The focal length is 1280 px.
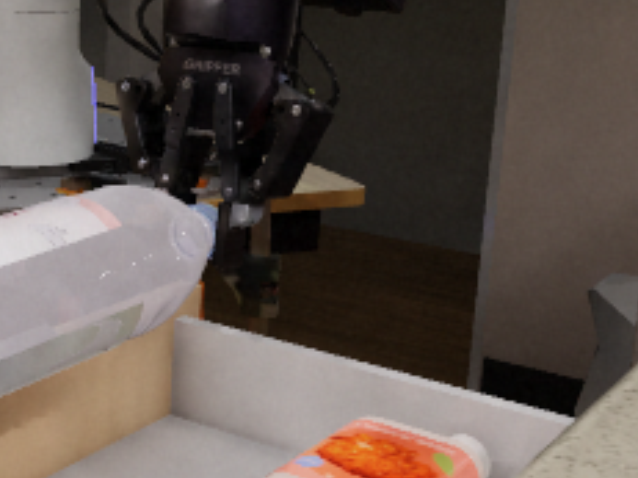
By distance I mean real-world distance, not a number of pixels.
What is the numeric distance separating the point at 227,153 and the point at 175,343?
0.592ft

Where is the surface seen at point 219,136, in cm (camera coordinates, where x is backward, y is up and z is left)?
(-71.2, 5.7, 5.6)

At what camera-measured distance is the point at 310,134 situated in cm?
70.1

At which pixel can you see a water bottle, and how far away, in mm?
[12,297], 561 mm

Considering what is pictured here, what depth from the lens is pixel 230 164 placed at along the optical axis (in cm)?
71.4

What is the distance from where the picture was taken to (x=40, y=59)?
3.785 ft

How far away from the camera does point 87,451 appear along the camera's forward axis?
780 millimetres

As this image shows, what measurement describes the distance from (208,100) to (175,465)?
225mm

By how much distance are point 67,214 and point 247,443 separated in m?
0.259

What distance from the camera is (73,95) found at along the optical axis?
119.2 cm

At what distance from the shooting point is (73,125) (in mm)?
1193

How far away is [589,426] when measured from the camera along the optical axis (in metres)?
0.560

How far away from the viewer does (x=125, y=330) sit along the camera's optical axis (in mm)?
635

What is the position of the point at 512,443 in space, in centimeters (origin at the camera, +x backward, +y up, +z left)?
(-73.8, -11.5, -10.7)
